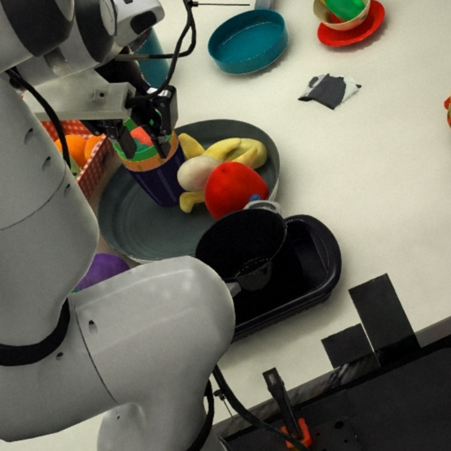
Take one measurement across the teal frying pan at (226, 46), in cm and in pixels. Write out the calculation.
Actual size ≈ 11.9 cm
Opposite edges: (219, 69), (279, 13)
Size in the image = √((279 - 219)² + (69 - 13)²) = 82 px
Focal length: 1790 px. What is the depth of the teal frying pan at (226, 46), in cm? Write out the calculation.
Distance from the camera = focal length × actual size / size in the image = 1790 × 11.9 / 82 = 259.8 cm
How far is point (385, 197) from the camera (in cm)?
220.0
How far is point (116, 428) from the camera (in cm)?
167.4
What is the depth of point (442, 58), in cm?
234.4
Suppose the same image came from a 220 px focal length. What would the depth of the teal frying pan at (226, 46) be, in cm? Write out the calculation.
Distance from the camera = focal length × actual size / size in the image = 220 × 11.9 / 82 = 31.9 cm
